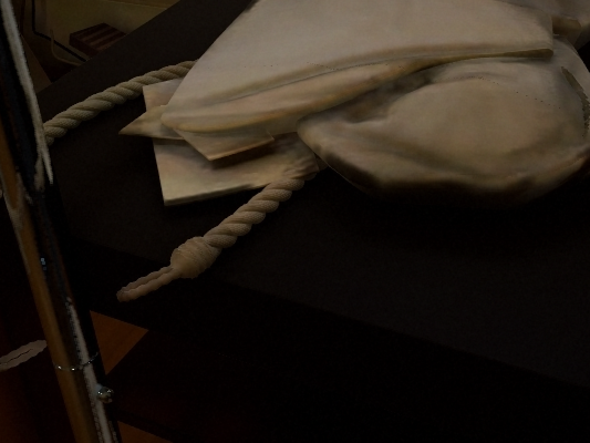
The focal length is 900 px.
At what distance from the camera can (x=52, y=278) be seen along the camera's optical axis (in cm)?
43.8

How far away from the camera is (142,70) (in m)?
0.599

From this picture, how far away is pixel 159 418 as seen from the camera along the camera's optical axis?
0.654 meters

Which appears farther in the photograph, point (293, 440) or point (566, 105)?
point (293, 440)

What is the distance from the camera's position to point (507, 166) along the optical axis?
1.333ft

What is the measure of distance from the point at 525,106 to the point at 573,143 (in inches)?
1.24

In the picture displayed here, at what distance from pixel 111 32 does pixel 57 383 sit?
1.078 meters

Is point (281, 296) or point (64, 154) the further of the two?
point (64, 154)

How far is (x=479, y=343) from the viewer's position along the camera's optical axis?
14.42 inches

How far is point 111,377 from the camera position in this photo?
692 mm

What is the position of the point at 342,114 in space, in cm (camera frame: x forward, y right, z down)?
(46.0, 2.4, -5.5)

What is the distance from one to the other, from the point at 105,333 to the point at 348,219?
687mm

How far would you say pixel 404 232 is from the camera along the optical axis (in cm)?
43.2

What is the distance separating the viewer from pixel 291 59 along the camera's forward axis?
1.613 ft

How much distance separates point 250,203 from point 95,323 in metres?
0.694

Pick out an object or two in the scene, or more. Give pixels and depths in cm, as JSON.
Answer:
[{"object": "white cloth", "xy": [503, 96], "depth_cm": 43.8}, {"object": "metal clothes rack", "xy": [42, 228], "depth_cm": 42.1}, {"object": "twisted rope", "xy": [242, 220], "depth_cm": 43.1}]

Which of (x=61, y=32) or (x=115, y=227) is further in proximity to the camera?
(x=61, y=32)

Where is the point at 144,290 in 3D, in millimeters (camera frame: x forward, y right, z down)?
(393, -66, 30)
